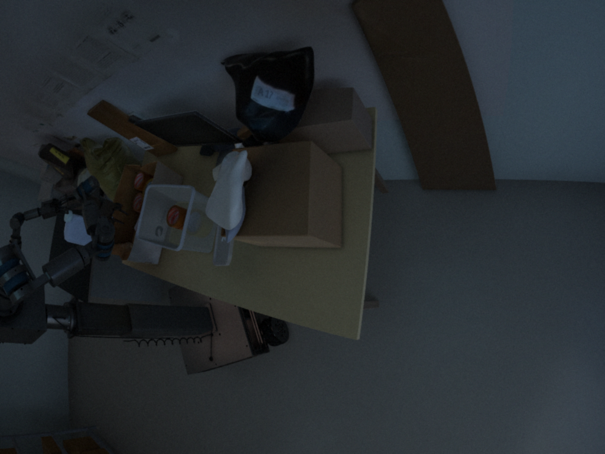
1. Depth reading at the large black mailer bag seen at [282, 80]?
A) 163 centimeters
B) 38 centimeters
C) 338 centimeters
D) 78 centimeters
D) 78 centimeters
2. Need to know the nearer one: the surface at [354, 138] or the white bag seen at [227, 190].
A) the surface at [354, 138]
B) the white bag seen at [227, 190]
B) the white bag seen at [227, 190]
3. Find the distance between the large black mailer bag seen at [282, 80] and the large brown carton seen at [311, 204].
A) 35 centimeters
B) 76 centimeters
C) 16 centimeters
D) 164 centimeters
A) 35 centimeters
